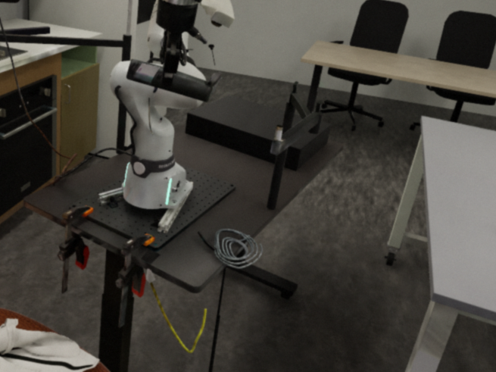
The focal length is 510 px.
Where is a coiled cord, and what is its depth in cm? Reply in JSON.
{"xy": [244, 247], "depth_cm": 133.4}
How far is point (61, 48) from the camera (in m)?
2.671
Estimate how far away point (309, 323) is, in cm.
218.4
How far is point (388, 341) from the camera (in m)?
2.137
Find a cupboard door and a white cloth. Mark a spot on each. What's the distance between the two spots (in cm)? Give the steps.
Cupboard door: at (75, 86), depth ~ 292.3 cm
White cloth: at (29, 367), depth ~ 123.1 cm
Offset in the image plane ~ 88.1 cm
Depth offset = 292.3 - 123.1 = 169.2 cm
Distance = sqrt(offset in the image plane**2 + depth offset**2) = sqrt(88.1**2 + 169.2**2) = 190.8 cm
